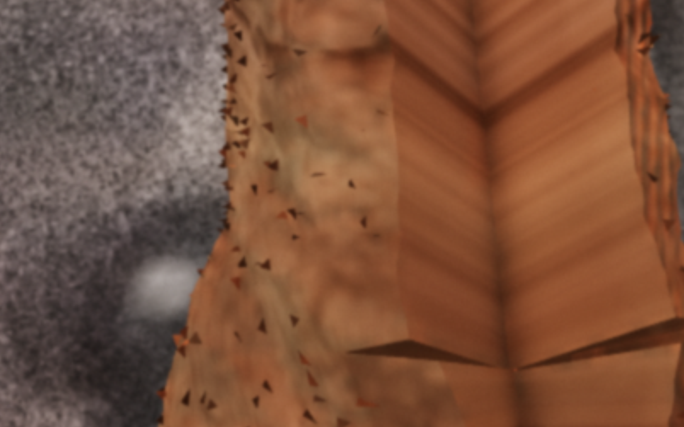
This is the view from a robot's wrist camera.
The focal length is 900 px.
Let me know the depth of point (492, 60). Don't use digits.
one hundred twelve millimetres

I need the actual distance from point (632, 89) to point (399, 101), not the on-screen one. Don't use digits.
twenty-seven millimetres

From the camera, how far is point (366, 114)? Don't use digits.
one hundred millimetres

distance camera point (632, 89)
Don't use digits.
one hundred two millimetres

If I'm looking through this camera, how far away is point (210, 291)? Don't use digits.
one hundred twenty millimetres

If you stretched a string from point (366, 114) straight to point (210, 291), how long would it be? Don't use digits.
thirty-six millimetres

